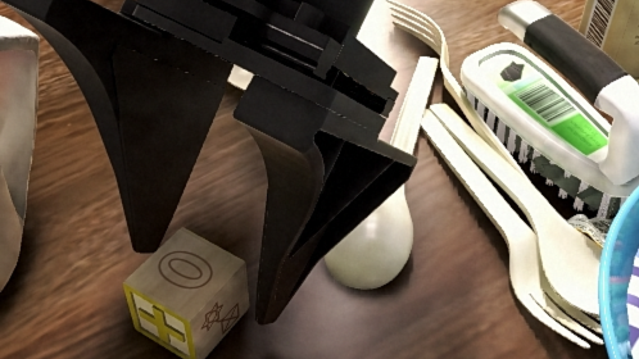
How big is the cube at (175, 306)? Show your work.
True size ≈ 4.3 cm
Endpoints: (148, 338), (225, 250)
Size in the image = √((225 − 148)² + (338 − 250)²) = 117 px
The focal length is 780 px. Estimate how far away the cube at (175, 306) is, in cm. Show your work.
Distance = focal length × true size ÷ size in the image = 780 × 4.3 ÷ 117 = 28.7 cm
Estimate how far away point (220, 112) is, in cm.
37.4
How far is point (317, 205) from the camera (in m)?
0.262
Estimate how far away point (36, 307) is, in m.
0.290
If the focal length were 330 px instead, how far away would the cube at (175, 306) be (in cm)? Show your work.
Distance = focal length × true size ÷ size in the image = 330 × 4.3 ÷ 117 = 12.1 cm
